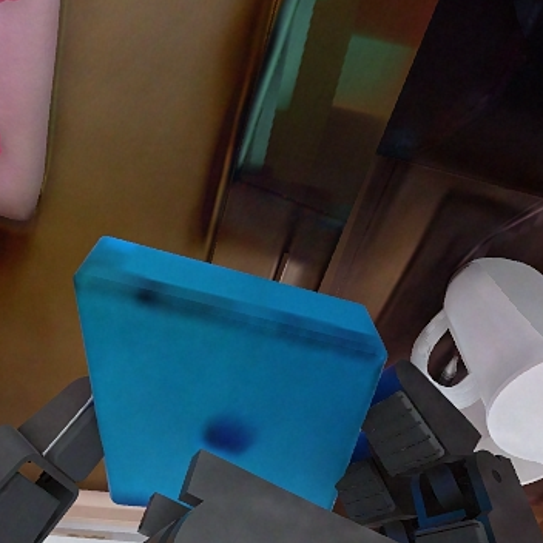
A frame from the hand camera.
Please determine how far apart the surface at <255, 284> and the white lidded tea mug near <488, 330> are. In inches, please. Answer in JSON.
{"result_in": 7.1}
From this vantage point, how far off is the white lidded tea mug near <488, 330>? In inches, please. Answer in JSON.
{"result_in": 8.8}
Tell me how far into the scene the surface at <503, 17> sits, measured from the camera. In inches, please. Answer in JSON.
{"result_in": 7.1}
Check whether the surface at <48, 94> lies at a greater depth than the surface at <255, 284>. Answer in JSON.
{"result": true}
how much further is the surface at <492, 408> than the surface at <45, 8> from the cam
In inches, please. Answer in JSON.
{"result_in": 3.1}
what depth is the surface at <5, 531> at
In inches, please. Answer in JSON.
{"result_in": 3.9}
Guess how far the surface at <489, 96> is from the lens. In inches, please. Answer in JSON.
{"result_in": 8.0}
